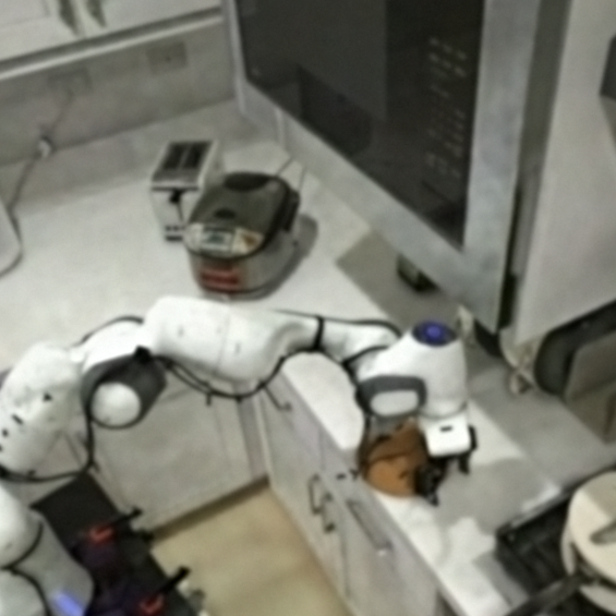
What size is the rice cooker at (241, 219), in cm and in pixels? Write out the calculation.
Physical size ≈ 32.3 cm
Edges: (235, 296), (246, 171)
Size in pixels = √((246 − 235)² + (296 − 171)²) = 125 px
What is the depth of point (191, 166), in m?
1.95
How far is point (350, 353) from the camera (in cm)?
113.9
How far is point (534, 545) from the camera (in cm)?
116.9
